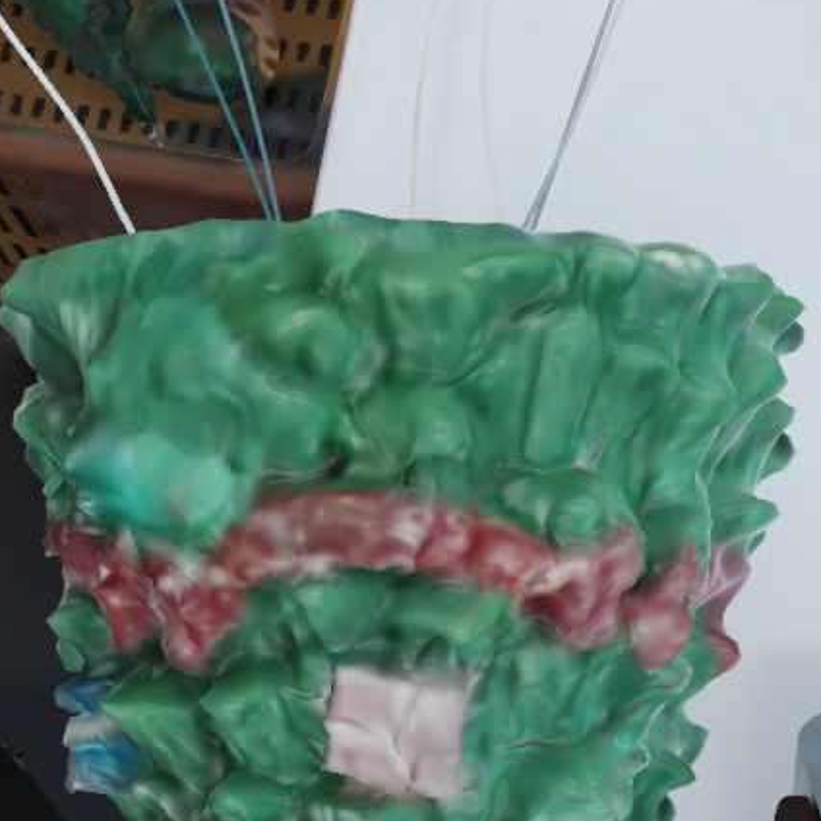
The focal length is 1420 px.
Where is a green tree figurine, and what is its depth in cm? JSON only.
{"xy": [457, 593], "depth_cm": 14.6}
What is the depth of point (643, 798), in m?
0.176
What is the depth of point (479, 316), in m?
0.144
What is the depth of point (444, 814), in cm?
15.6
